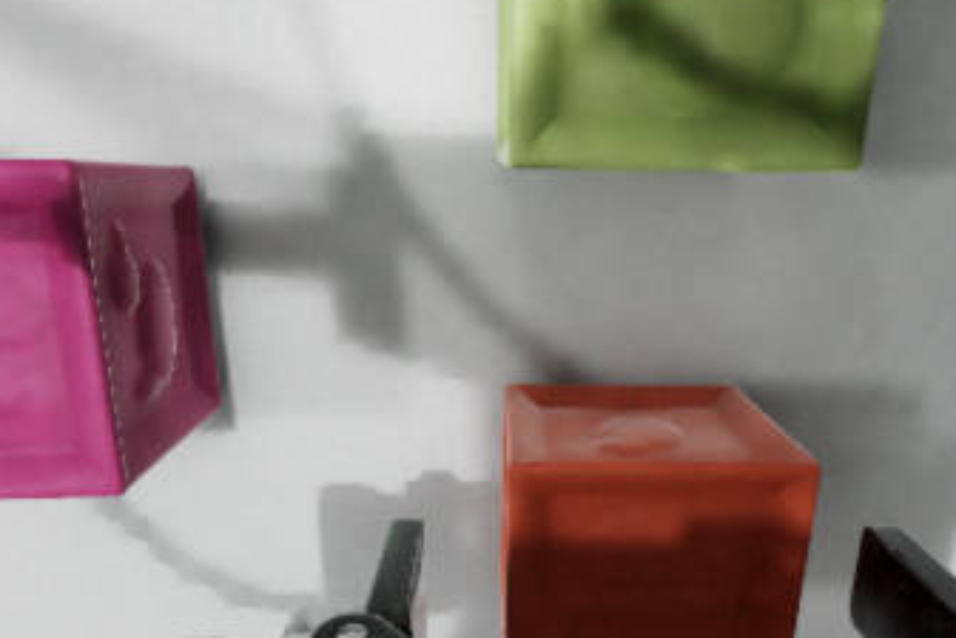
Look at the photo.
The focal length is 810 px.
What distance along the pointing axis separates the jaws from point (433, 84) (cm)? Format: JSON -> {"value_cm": 2.6}
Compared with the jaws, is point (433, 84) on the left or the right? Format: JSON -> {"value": "left"}
